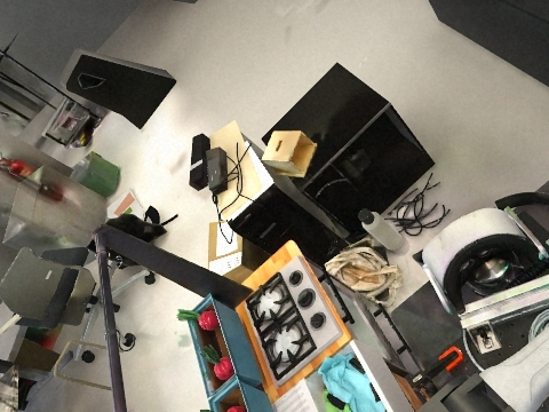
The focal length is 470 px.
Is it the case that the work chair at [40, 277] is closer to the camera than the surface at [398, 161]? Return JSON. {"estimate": false}
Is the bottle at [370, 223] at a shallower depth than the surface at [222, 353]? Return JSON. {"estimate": false}
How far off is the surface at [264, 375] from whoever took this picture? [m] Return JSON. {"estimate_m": 1.27}
